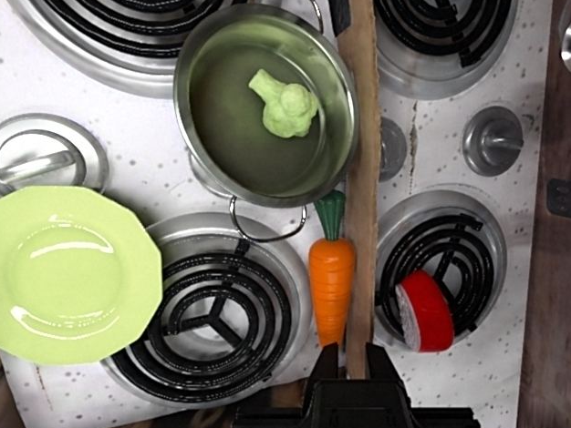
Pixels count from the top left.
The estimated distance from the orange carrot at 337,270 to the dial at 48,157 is 15 centimeters.
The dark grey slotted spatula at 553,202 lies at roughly 18 centimeters from the camera.
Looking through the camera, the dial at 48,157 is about 17 centimeters away.
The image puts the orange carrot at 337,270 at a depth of 18 centimeters.
